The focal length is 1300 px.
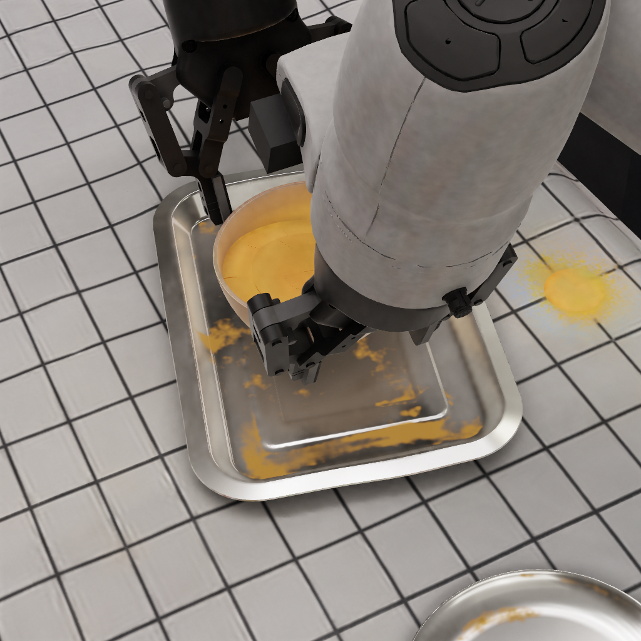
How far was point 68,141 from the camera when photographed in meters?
0.916

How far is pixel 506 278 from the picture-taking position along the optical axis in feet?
2.644

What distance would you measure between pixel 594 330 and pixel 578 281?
3.9 cm

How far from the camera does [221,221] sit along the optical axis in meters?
0.790

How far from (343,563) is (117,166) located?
0.355 m

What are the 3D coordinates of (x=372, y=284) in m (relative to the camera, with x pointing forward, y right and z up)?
(0.542, 0.022, 0.015)

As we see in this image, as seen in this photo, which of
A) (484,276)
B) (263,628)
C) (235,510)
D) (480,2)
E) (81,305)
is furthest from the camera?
(81,305)

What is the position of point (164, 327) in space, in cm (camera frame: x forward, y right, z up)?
(79.5, -9.5, -0.4)

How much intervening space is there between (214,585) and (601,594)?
197mm

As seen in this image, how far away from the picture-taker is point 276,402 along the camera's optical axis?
0.746 metres

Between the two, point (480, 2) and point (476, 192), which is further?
point (476, 192)

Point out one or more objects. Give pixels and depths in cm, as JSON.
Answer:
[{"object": "spilled orange powder", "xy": [564, 284], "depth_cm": 79.6}]

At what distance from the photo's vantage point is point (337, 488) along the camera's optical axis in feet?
2.329

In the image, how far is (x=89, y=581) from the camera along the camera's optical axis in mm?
676

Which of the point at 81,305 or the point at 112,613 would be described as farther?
the point at 81,305

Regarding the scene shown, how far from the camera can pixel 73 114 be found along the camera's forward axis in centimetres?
93.6

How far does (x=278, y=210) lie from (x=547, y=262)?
172mm

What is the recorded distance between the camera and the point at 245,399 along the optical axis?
29.52 inches
